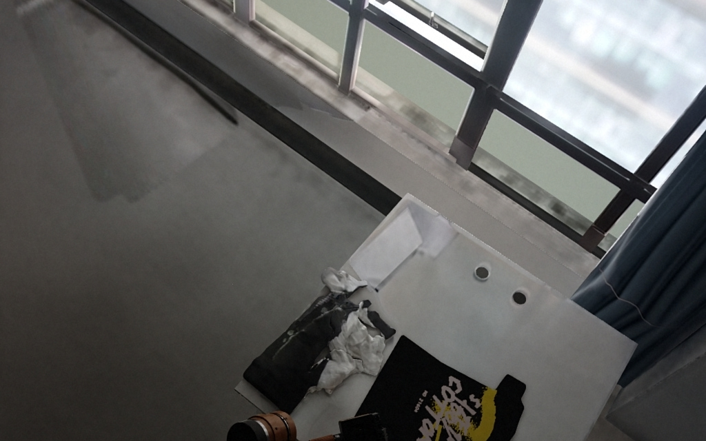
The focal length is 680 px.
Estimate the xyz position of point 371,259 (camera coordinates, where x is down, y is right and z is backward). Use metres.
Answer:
(0.173, 0.081, -3.029)

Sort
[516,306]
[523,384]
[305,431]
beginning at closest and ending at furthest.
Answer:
[305,431] → [523,384] → [516,306]

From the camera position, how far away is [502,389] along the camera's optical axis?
278.2 cm

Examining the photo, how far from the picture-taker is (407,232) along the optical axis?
3124 mm

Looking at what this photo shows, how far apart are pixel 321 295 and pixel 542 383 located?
0.987m

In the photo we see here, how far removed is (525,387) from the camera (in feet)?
9.179

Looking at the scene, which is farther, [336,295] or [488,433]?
[336,295]

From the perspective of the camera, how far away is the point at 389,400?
2.704 metres

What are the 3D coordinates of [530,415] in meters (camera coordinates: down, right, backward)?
(0.783, 0.714, -2.745)

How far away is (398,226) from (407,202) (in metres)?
0.145

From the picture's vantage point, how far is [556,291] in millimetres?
3055

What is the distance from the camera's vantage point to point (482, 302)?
298.5 centimetres

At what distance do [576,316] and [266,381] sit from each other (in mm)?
1380

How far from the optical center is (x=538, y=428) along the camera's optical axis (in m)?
2.720

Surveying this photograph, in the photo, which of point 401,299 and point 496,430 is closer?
point 496,430

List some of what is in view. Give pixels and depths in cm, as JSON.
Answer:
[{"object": "crumpled white cloth", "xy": [345, 282], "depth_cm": 291.5}, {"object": "white paper sheet", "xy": [374, 269], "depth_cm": 300.6}]

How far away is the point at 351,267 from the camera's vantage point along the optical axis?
3001 mm

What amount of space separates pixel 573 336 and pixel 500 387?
0.430 m
